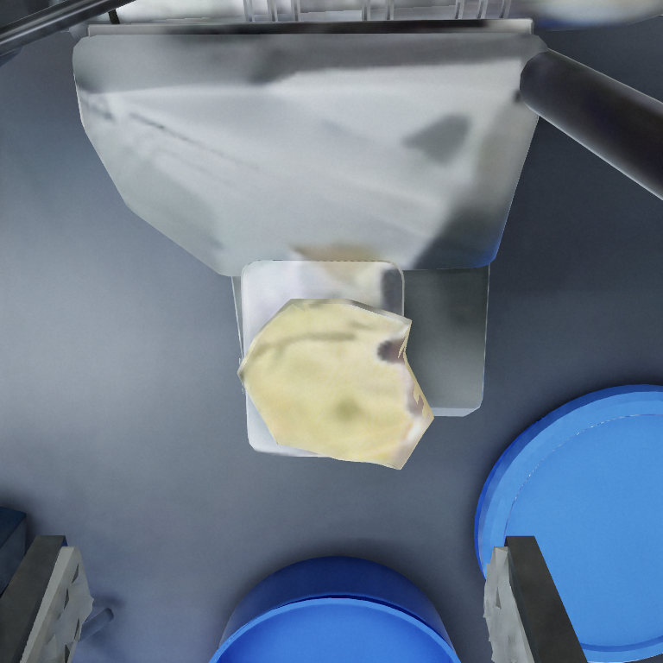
The hand is nearer to either the spot at x=655, y=345 or the spot at x=535, y=375, and that one is the spot at x=535, y=375.
The in-plane displacement between the gripper axis and the spot at x=10, y=63 amounts to eighty-three millimetres left and fifty-four millimetres up.
